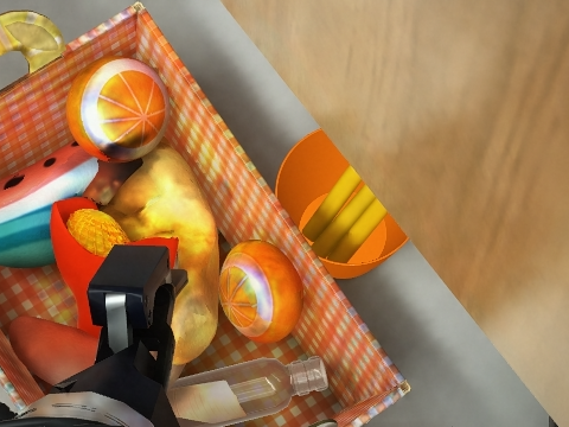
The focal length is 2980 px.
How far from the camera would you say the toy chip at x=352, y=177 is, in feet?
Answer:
5.4 feet
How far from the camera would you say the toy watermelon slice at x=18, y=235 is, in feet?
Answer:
5.2 feet
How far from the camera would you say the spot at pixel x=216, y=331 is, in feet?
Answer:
5.4 feet
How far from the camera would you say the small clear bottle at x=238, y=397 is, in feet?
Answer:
5.3 feet
